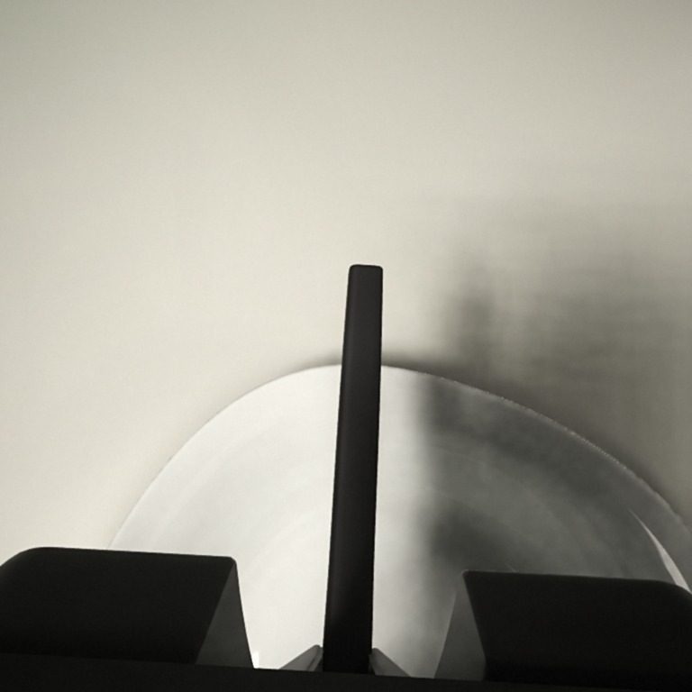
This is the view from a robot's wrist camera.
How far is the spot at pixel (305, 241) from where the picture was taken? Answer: The image puts the spot at pixel (305, 241) at a depth of 27.8 cm.
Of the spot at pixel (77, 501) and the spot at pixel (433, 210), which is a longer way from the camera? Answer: Comparing the spot at pixel (433, 210) and the spot at pixel (77, 501), the more distant object is the spot at pixel (433, 210).
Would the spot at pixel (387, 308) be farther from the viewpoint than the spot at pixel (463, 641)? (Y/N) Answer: Y
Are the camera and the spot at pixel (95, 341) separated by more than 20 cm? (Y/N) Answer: Y
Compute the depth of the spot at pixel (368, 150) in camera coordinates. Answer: The camera is separated from the spot at pixel (368, 150) by 29.2 cm.
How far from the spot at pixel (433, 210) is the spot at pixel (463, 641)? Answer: A straight line from the spot at pixel (463, 641) to the spot at pixel (433, 210) would be 25.0 cm long.
